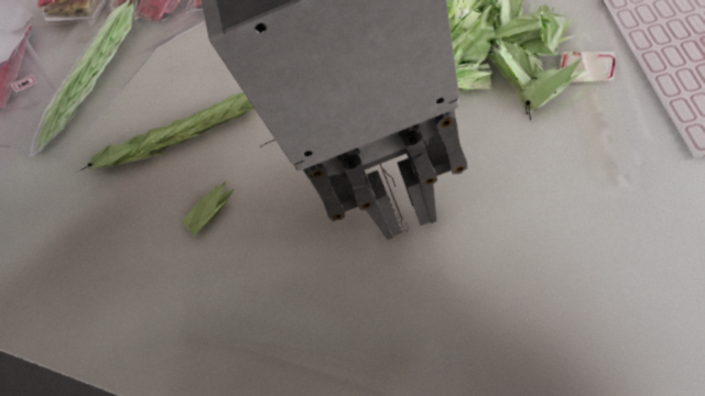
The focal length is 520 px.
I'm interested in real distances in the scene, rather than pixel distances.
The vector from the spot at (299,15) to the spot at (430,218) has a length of 21 cm.
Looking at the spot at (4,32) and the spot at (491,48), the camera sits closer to the spot at (491,48).
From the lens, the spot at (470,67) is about 43 cm away.
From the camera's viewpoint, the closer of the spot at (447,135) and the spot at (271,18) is the spot at (271,18).
